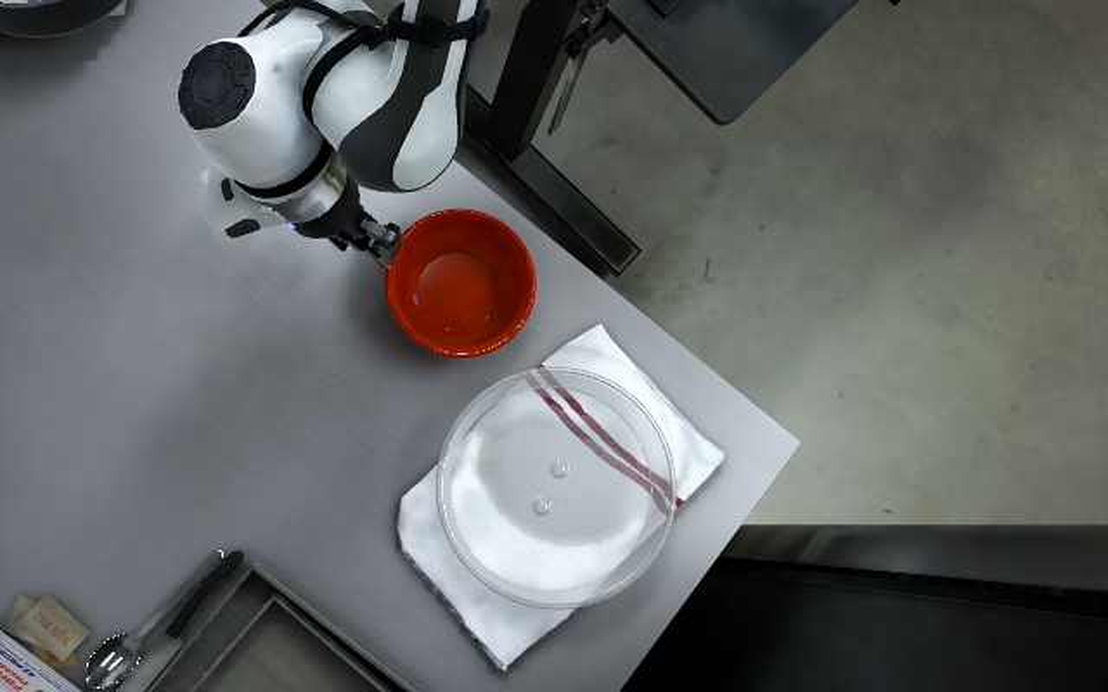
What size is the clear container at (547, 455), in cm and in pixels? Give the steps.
Real size ≈ 25.6 cm
Opposite edges: (556, 366), (556, 608)
Size in the image = 608 - 366 = 242 px
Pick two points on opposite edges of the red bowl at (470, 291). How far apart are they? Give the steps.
Real size ≈ 16.3 cm
Opposite edges: (427, 350), (494, 218)
Size in the image = √((494 - 427)² + (350 - 218)²) = 148 px
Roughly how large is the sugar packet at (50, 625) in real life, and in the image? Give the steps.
Real size ≈ 5.9 cm
Opposite edges: (32, 609), (76, 648)
Size in the image = √((76 - 32)² + (648 - 609)²) = 59 px
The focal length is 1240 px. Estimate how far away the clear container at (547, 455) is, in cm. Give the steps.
Depth = focal length · real size / size in the image = 1240 · 25.6 / 242 = 131.2 cm
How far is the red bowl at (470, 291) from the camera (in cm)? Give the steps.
Depth = focal length · real size / size in the image = 1240 · 16.3 / 148 = 136.6 cm
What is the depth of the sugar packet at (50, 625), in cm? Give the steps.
Depth = focal length · real size / size in the image = 1240 · 5.9 / 59 = 124.0 cm
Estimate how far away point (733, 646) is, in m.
1.366
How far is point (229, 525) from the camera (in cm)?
131.3
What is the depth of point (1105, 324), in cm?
251.7
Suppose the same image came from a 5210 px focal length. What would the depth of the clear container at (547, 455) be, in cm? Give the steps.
Depth = focal length · real size / size in the image = 5210 · 25.6 / 242 = 551.1 cm
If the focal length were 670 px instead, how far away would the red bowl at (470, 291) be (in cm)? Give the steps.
Depth = focal length · real size / size in the image = 670 · 16.3 / 148 = 73.8 cm
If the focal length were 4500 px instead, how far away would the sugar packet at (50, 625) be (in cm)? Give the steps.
Depth = focal length · real size / size in the image = 4500 · 5.9 / 59 = 450.0 cm
